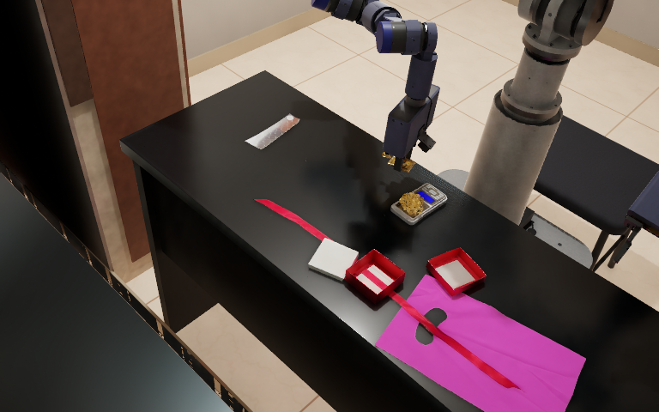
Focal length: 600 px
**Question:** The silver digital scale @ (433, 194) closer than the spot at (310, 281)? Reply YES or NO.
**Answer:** NO

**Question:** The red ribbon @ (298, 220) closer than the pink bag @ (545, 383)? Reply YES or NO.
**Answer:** NO

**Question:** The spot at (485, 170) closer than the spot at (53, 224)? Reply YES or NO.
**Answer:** YES

